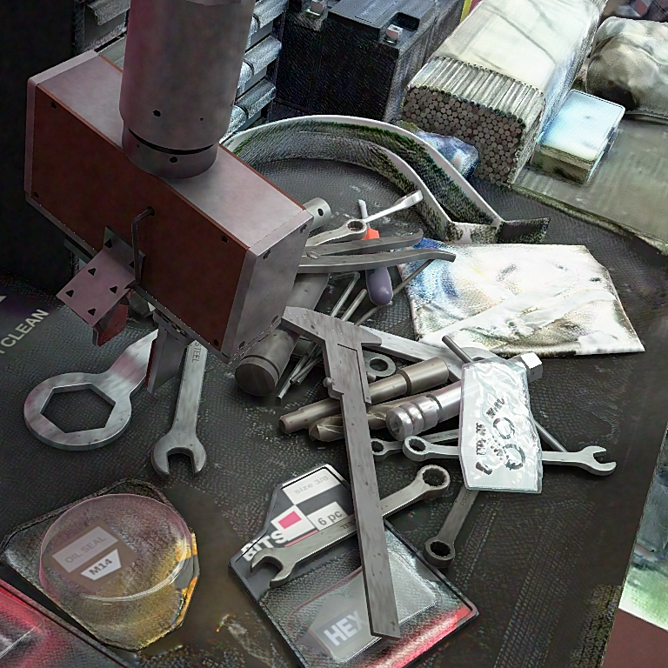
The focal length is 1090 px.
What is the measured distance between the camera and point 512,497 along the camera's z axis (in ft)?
2.102

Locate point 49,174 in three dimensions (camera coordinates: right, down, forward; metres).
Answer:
(-0.148, -0.083, 0.565)

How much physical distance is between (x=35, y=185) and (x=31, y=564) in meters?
0.198

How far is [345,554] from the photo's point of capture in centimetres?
58.4

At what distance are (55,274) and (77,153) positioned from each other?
18.1cm

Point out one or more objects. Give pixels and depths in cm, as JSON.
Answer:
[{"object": "steel caliper", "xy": [344, 386], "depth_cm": 65.7}, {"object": "curved metal strap", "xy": [392, 149], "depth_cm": 89.9}, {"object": "large hex ring wrench", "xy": [115, 377], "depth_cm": 65.5}, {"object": "round clear package", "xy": [98, 564], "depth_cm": 53.5}]

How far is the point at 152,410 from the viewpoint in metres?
0.647

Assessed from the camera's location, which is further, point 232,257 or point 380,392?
point 380,392

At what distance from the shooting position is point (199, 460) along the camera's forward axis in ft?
2.010

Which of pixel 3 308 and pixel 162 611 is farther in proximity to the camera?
pixel 3 308

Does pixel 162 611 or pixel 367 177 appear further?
pixel 367 177

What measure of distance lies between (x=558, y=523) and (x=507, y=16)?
55.4cm

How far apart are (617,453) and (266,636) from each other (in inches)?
10.37

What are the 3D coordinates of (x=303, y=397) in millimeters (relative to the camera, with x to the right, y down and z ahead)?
(-19, 39, 678)

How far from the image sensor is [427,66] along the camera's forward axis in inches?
35.63

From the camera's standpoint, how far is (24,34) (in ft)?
1.997

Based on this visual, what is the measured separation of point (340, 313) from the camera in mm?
749

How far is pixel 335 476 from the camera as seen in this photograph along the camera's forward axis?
625 millimetres
